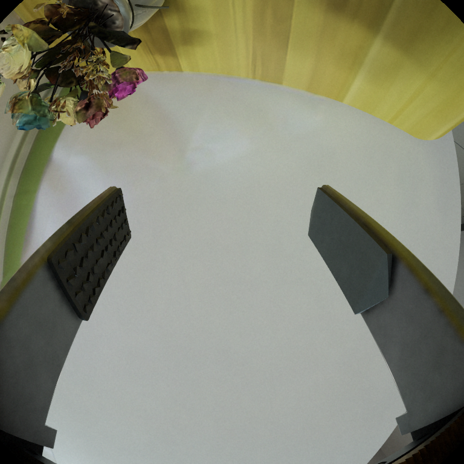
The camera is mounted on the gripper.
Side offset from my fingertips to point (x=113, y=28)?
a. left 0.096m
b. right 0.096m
a. left 0.096m
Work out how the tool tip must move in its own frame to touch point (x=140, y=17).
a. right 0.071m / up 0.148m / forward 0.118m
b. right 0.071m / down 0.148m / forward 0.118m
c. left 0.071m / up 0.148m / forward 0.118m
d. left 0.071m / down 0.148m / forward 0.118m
c. left 0.071m / up 0.148m / forward 0.118m
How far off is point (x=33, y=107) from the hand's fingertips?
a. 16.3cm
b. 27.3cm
a. 16.3cm
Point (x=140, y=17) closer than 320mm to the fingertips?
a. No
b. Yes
b. Yes
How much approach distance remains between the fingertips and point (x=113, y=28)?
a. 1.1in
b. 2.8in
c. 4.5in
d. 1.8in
c. 4.5in
